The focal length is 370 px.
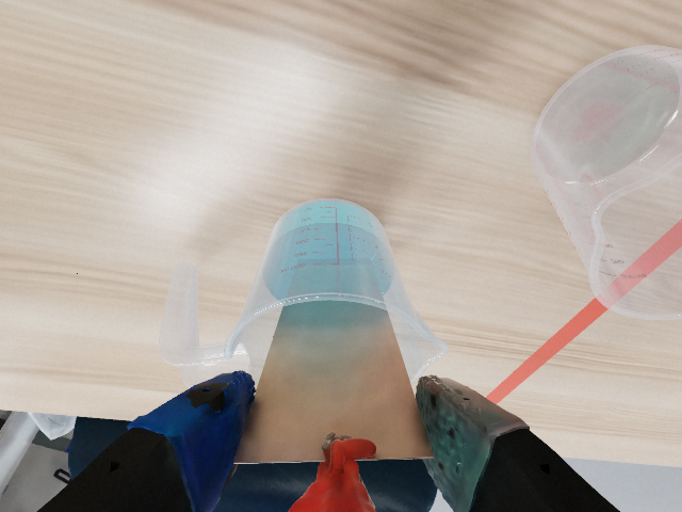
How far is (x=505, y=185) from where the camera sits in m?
0.211

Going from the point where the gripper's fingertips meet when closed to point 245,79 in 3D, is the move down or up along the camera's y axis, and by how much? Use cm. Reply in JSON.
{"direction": "up", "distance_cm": 11.6}

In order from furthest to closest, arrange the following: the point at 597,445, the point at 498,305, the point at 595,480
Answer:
the point at 595,480 → the point at 597,445 → the point at 498,305

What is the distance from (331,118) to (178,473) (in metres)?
0.158

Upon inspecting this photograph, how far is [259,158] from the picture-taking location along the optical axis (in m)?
0.196

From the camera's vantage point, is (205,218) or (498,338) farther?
(498,338)

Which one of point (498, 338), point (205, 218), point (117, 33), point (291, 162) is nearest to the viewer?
point (117, 33)

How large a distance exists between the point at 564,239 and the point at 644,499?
81.5 centimetres

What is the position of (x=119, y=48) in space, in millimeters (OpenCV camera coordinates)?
(-96, -90, 160)

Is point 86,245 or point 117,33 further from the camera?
point 86,245

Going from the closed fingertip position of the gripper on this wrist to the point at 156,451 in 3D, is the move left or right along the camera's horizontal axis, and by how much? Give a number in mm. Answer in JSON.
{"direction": "left", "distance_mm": 32}

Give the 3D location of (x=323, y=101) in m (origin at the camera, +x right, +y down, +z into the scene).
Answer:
(-0.008, -0.074, 0.177)

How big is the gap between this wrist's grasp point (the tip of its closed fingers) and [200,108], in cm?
14.3

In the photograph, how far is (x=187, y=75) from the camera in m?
0.168

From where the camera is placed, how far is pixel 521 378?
358 millimetres

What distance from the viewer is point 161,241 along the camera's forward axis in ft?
0.763

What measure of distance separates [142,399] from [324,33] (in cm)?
37.0

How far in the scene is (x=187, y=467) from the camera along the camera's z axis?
0.241 feet

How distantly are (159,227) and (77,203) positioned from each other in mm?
45

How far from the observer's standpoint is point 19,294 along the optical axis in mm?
262

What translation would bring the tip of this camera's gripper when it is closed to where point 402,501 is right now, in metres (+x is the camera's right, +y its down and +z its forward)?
(0.082, 0.284, 0.373)

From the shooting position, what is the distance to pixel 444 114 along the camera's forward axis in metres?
0.183

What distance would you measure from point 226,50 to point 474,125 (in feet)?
0.402

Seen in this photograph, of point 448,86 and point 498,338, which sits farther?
point 498,338

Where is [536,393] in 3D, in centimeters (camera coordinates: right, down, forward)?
(20.1, 14.0, 37.9)

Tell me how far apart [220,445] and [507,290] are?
242 millimetres

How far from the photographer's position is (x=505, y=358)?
1.096 ft
